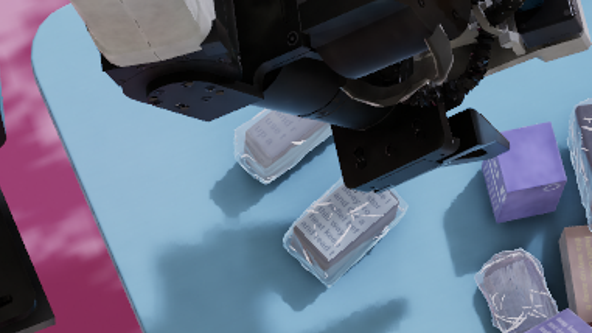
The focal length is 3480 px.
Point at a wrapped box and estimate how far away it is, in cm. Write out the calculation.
Location: (339, 241)
Edges: (320, 197), (369, 250)
Apparent span = √((369 − 320)² + (250 − 197)²) = 72 px
Actual span ≈ 4.0 cm
Depth = focal length × actual span / apparent span = 3480 × 4.0 / 72 = 193.3 cm
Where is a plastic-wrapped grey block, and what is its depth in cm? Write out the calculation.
Location: (519, 276)
Edges: (489, 308), (546, 284)
Apparent span = √((546 − 489)² + (308 − 284)²) = 62 px
Actual span ≈ 3.3 cm
Depth = focal length × actual span / apparent span = 3480 × 3.3 / 62 = 185.2 cm
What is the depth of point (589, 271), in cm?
186.5
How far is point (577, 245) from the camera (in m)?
1.870
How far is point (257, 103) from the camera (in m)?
1.674
